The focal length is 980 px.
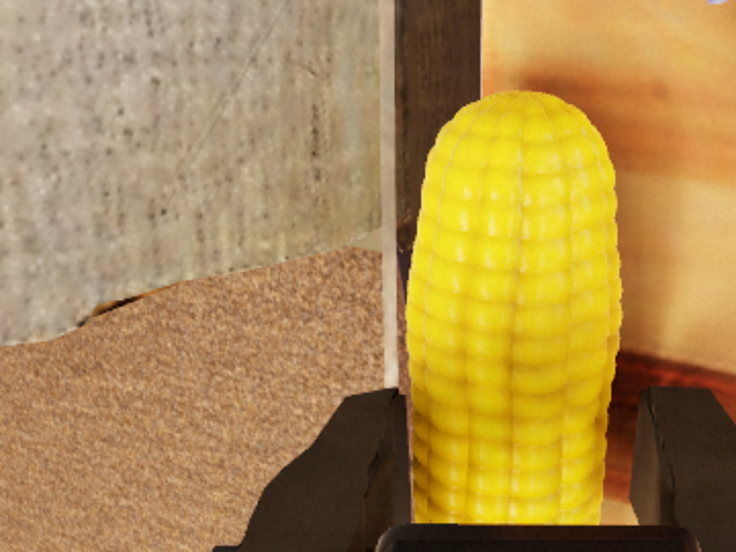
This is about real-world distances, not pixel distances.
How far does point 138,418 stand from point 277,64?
0.972 m

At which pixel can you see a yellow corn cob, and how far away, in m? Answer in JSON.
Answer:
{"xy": [520, 197], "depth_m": 0.131}

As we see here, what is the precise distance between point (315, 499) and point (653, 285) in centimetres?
6.6

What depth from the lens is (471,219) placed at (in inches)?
5.28

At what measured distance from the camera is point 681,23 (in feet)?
0.457

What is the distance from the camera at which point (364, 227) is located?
0.655 ft

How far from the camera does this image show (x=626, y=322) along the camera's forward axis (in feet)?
0.518

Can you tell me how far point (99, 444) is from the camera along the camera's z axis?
1152 mm

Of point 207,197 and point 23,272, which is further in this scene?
point 207,197

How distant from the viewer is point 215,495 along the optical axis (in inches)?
41.98

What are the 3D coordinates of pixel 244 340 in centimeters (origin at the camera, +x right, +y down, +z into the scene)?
(-11.6, 6.3, 97.4)

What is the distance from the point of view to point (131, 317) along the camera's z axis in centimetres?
105.6

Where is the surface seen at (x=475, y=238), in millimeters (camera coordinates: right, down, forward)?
(15, -5, 135)

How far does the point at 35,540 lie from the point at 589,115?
1.264 m

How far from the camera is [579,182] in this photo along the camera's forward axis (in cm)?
13.2

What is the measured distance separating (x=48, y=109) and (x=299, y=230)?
5.4 centimetres

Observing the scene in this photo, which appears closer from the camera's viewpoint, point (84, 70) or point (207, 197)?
point (84, 70)
